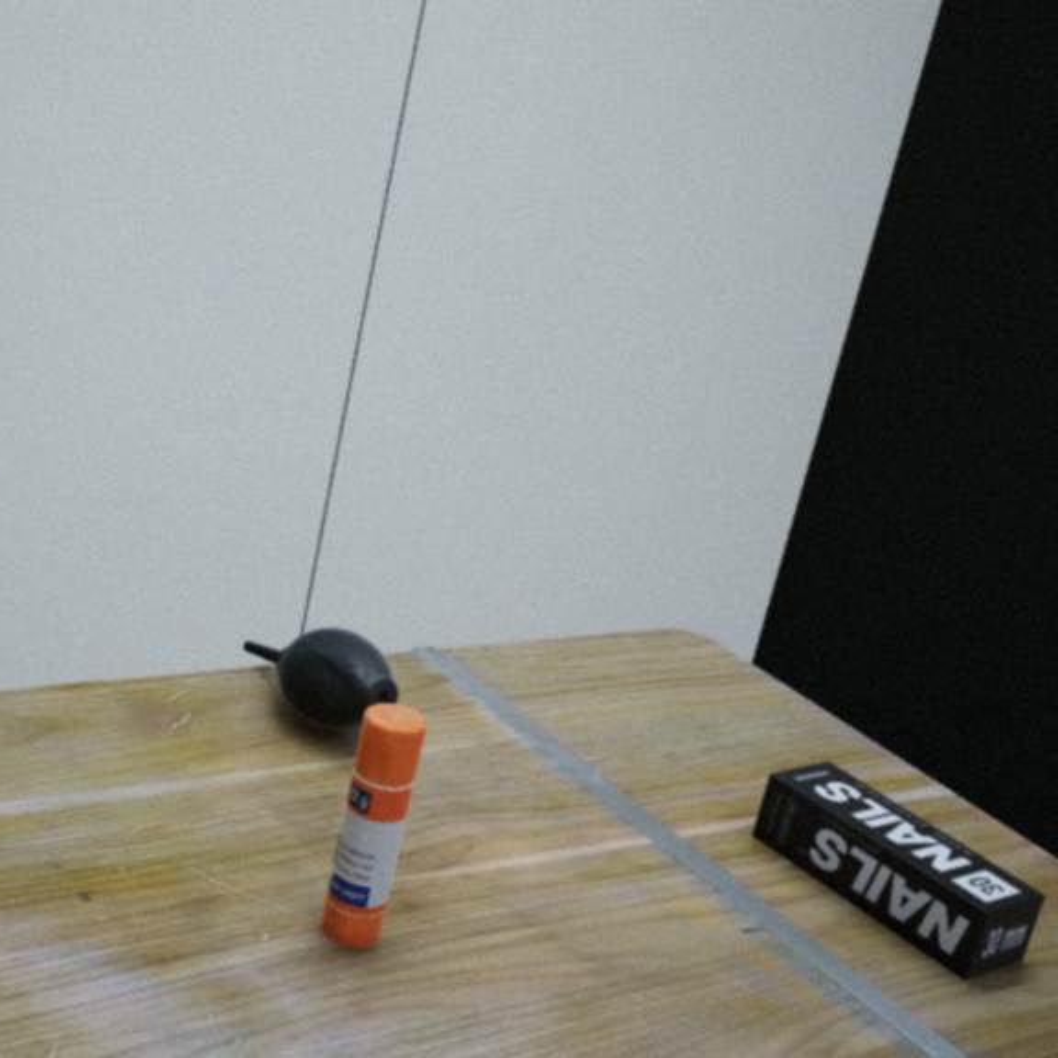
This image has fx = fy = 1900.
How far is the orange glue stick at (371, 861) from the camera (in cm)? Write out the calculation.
Physical size ≈ 2.6 cm
Endpoints: (334, 853), (394, 866)
Size in the image = sqrt((394 - 334)^2 + (866 - 853)^2) = 61 px
Depth = focal length * physical size / size in the image = 1900 * 2.6 / 61 = 81.0 cm
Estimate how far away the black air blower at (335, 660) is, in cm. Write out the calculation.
Physical size ≈ 5.3 cm
Endpoints: (286, 699), (365, 637)
Size in the image = sqrt((365 - 286)^2 + (699 - 637)^2) = 100 px
Depth = focal length * physical size / size in the image = 1900 * 5.3 / 100 = 100.7 cm
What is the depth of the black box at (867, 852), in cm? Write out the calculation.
Physical size ≈ 14.4 cm
Endpoints: (766, 789), (1025, 951)
Size in the image = sqrt((1025 - 766)^2 + (951 - 789)^2) = 305 px
Depth = focal length * physical size / size in the image = 1900 * 14.4 / 305 = 89.7 cm
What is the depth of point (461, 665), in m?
1.113
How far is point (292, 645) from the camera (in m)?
0.995
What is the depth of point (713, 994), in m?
0.829
